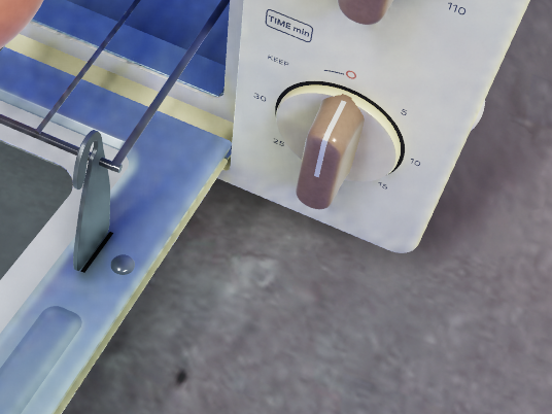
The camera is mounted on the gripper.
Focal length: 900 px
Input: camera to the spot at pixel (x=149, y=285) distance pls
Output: 11.9 in
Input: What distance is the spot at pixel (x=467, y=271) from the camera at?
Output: 12.4 in
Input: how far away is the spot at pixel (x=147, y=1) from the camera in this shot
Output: 12.7 in
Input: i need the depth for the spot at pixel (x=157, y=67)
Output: 11.6 in
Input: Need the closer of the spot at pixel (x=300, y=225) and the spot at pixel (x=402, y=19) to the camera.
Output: The spot at pixel (x=402, y=19)
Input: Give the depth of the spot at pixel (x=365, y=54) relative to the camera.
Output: 8.6 in
